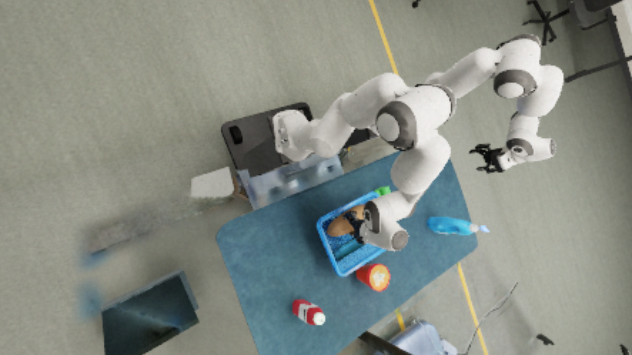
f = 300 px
Input: Report the depth value at the blue basket at (355, 261).
Output: 132 centimetres
Input: The blue detergent bottle at (442, 228) closer than the brown plush animal at (340, 224)? (yes/no)
Output: No
Input: depth check: pixel (297, 297) vs pixel (425, 257), which is farther
Output: Pixel (425, 257)
